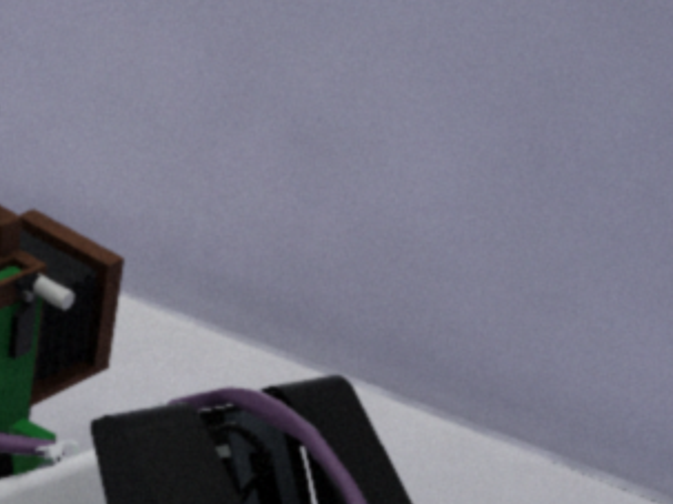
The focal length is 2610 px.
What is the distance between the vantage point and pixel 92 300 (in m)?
1.512

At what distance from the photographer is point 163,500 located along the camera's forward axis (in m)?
0.849

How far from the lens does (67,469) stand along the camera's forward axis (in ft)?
3.162

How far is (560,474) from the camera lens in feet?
5.600

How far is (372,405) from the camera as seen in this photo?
1742 mm

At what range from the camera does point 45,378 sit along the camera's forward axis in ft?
4.946

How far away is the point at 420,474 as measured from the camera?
66.11 inches

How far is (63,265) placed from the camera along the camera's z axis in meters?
1.503

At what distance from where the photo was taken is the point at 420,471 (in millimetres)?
1681

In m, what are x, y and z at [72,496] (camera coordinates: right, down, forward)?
(-0.098, 0.090, 0.960)
